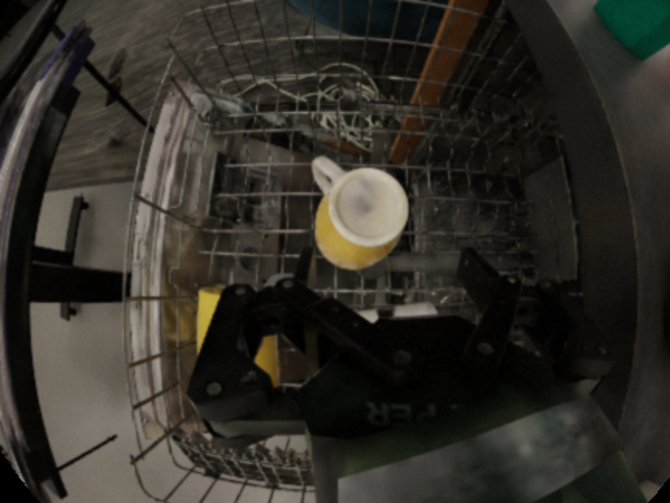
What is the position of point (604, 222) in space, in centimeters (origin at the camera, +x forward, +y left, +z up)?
(9.3, -13.4, 1.1)

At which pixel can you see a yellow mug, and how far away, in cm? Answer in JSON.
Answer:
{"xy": [362, 213], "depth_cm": 21.2}

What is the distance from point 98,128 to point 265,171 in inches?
55.07

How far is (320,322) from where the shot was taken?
0.087 metres

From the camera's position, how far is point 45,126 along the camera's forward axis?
0.172 m

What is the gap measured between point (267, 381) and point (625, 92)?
0.764 ft

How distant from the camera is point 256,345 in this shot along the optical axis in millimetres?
109

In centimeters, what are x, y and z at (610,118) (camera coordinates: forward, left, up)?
(7.9, -13.7, 6.3)

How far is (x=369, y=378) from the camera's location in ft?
0.237

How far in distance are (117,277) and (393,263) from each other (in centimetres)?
55.8

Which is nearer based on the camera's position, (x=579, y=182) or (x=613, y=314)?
(x=613, y=314)

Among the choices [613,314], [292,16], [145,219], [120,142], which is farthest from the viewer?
[292,16]

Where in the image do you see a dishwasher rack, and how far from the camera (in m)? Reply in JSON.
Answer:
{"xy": [549, 193], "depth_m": 0.295}

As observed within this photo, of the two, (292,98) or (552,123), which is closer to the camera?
(552,123)

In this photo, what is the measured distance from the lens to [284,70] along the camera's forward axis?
102.9 cm

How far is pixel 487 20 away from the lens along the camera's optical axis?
246mm

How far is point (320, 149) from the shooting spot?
545 millimetres

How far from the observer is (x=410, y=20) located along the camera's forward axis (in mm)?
555

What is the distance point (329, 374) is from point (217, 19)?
1.790 m
